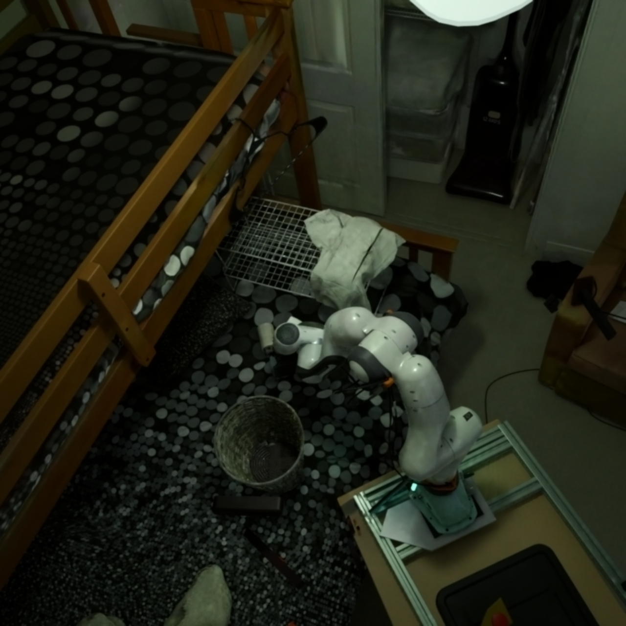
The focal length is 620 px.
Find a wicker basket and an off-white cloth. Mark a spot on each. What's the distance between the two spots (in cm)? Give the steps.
Wicker basket: at (225, 454), depth: about 192.4 cm
Off-white cloth: at (335, 257), depth: about 209.7 cm
Gap across the image: about 71.7 cm
Depth gap = 209.7 - 192.4 = 17.3 cm
Total distance = sqrt(gap across the image^2 + depth gap^2) = sqrt(71.7^2 + 17.3^2) = 73.8 cm
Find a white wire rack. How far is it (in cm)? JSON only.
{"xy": [296, 293], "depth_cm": 230.3}
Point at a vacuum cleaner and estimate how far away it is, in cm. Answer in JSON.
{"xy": [464, 186], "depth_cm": 365.0}
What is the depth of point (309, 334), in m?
1.869
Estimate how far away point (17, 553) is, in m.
1.374
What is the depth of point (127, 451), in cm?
218.2
